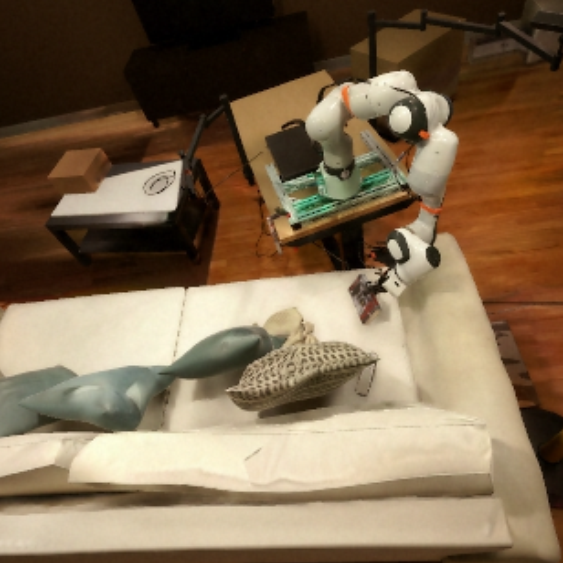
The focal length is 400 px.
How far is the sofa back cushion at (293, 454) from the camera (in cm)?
97.3
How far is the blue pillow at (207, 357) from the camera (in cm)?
133.2
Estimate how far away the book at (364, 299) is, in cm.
162.8
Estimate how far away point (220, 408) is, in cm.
145.7
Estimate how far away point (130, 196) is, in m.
2.451
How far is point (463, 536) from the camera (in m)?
0.848
